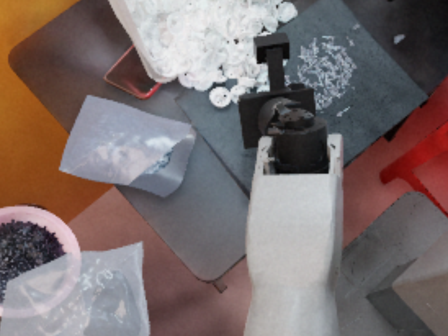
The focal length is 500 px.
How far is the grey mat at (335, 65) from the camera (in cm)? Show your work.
Physical span ≈ 24.9 cm
Edges: (297, 16), (387, 132)
Span in the image = √((387 − 297)² + (132 − 16)²) = 147 px
Distance = focal length × physical span ÷ span in the image = 500 × 24.9 ÷ 147 = 84.7 cm
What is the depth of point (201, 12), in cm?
78.3
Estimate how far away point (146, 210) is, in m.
0.78
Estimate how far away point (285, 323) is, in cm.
47.4
